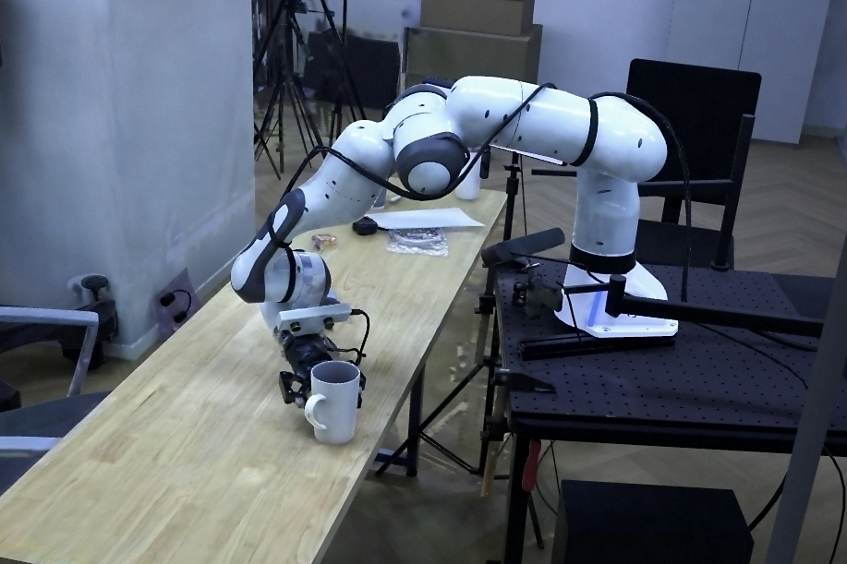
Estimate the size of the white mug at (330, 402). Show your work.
Physical size ≈ 14.6 cm
Endpoints: (326, 443), (336, 360)
Size in pixels = √((336 − 326)² + (443 − 360)²) = 84 px
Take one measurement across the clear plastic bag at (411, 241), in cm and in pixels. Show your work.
Physical size ≈ 15.6 cm
Endpoints: (387, 241), (446, 241)
Size in pixels = 446 − 387 = 59 px
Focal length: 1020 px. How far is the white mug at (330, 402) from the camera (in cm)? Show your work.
Distance = focal length × physical size / size in pixels = 1020 × 14.6 / 84 = 177.3 cm
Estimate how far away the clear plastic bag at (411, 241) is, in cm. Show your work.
Distance = focal length × physical size / size in pixels = 1020 × 15.6 / 59 = 269.7 cm
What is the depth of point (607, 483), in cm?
224.2
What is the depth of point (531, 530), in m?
2.726
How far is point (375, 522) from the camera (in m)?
2.709
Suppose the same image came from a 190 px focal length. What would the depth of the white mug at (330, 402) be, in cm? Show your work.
Distance = focal length × physical size / size in pixels = 190 × 14.6 / 84 = 33.0 cm
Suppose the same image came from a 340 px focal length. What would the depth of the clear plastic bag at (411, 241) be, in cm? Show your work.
Distance = focal length × physical size / size in pixels = 340 × 15.6 / 59 = 89.9 cm
